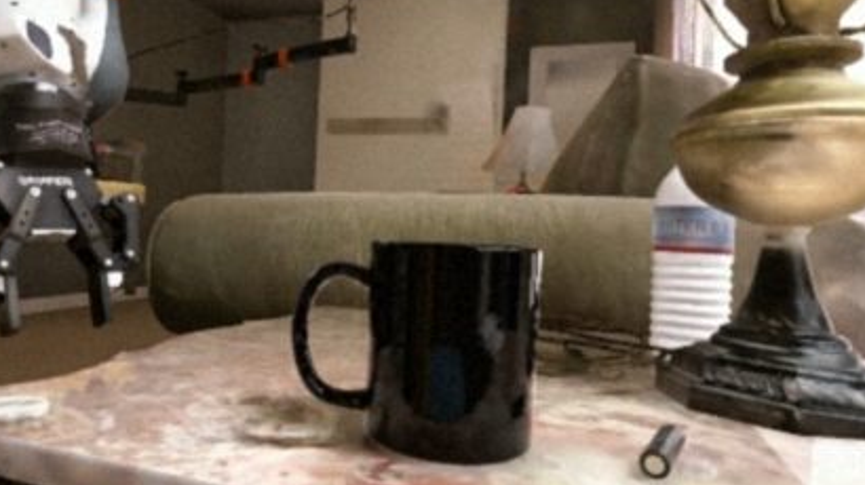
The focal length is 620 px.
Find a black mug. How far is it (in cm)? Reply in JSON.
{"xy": [458, 344], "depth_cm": 27.0}
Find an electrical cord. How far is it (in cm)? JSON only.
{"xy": [574, 357], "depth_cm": 50.6}
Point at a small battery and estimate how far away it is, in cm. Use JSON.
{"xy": [667, 439], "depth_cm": 28.4}
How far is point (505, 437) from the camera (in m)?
0.274
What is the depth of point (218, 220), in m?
0.905
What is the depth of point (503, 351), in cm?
27.3
